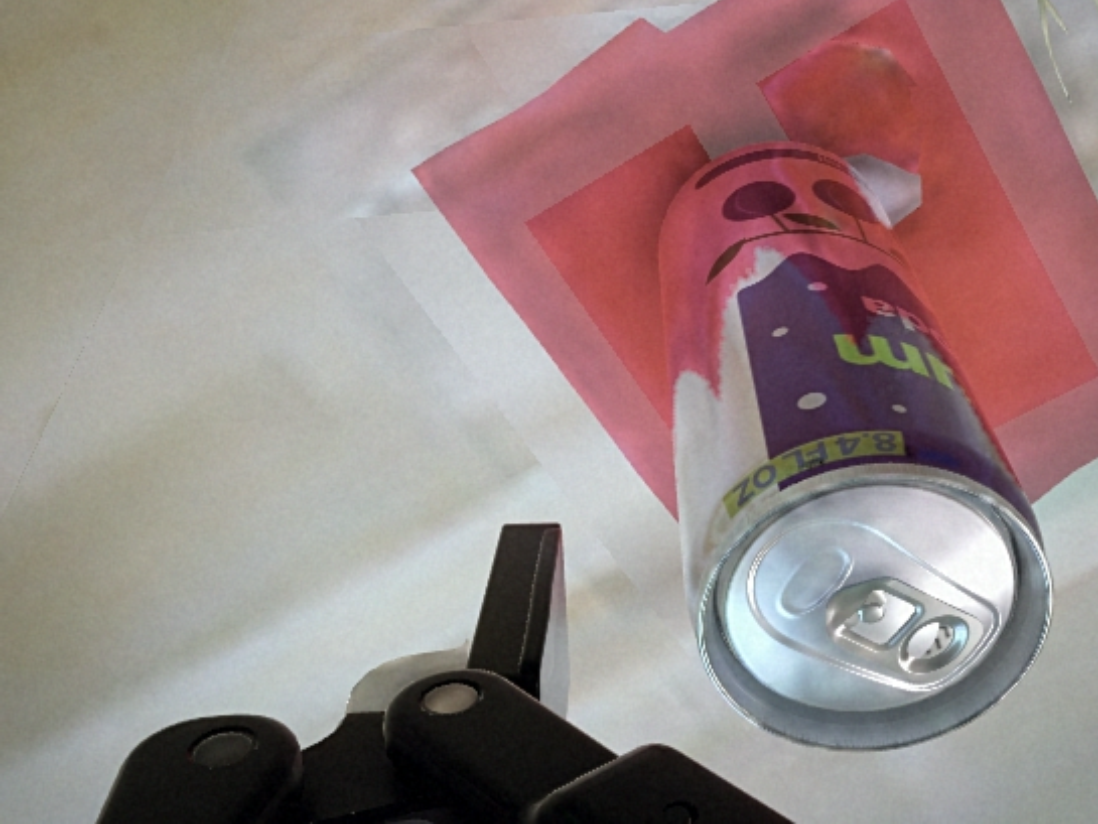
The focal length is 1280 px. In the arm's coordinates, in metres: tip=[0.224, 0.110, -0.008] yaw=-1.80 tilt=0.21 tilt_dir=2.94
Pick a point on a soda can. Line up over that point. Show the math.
Soda can: at (879, 639)
Where the gripper would land: (880, 510)
Error right in the image: about 0.001 m
Error up in the image: about -0.022 m
Image right, in the arm's axes = (cos(yaw), sin(yaw)) = (cos(-1.80), sin(-1.80)) = (-0.227, -0.974)
Image up, in the arm's axes = (-sin(yaw), cos(yaw)) = (0.974, -0.227)
Move = error right * image right + error up * image up = 0.001 * (-0.227, -0.974) + (-0.022) * (0.974, -0.227) = (-0.022, 0.004) m
Target = tip + move = (0.224, 0.110) + (-0.022, 0.004) = (0.202, 0.114) m
Length of the move = sqrt((-0.022)^2 + 0.004^2) = 0.022 m
Already lined up (within 0.02 m)? 0.022 >= 0.02, so no
